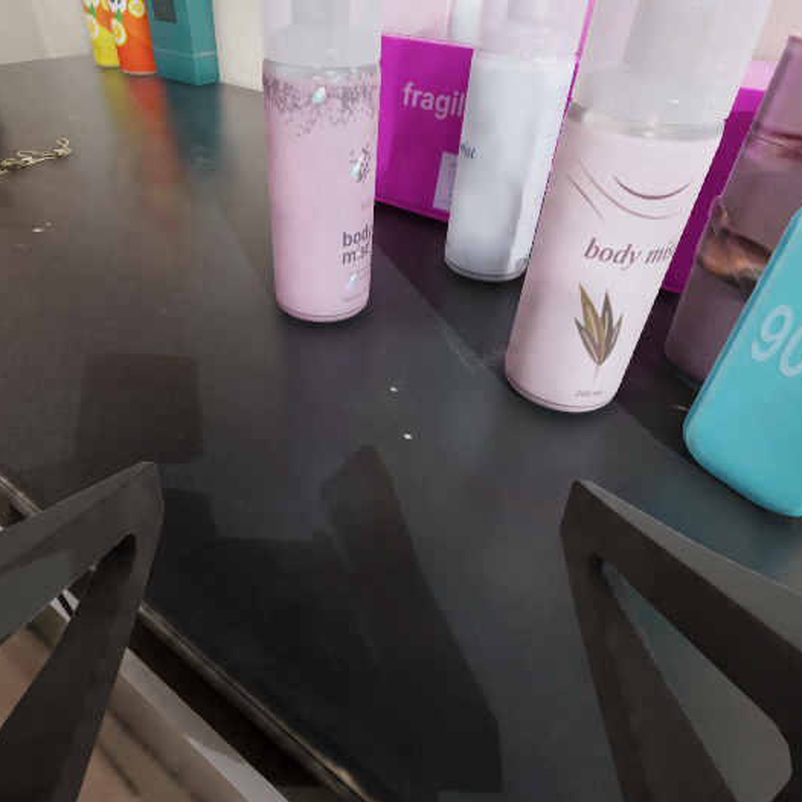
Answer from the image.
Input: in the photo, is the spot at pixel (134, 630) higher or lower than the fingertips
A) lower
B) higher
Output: A
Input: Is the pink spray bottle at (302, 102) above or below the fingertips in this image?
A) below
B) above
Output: B
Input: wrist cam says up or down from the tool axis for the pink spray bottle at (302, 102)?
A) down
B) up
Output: B
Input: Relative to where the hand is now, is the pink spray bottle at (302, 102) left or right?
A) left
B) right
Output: A
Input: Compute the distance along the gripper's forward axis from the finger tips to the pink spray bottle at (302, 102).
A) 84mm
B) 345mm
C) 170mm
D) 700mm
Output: C
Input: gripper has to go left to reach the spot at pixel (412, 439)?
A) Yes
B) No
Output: B
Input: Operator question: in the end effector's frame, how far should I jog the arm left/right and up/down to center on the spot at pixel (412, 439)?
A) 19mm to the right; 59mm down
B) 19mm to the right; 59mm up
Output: A
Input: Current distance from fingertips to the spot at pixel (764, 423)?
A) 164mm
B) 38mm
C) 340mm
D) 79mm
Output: A
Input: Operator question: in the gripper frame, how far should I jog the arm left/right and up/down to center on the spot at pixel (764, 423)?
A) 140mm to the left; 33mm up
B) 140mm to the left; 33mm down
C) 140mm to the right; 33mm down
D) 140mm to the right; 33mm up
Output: C
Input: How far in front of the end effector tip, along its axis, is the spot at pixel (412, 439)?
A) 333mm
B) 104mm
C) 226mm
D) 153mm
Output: B
